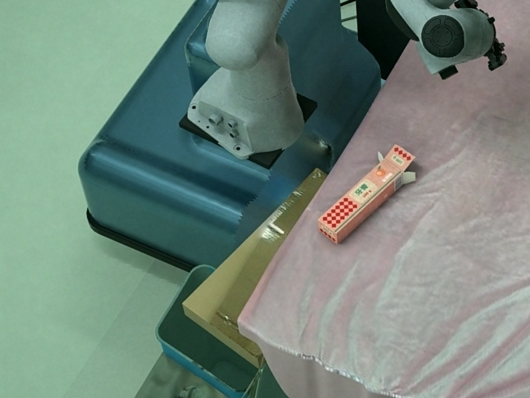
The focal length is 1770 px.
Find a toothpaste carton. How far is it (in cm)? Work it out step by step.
Location: (379, 190)
Edges: (318, 229), (410, 154)
Apparent span = √((410 − 318)² + (229 − 154)²) = 119 px
True span ≈ 22.1 cm
Distance from the camera = focal length × true span ÷ apparent span = 1770 × 22.1 ÷ 119 = 328.7 cm
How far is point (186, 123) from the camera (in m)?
3.345
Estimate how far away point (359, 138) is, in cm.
331.7
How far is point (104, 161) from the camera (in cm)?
374.5
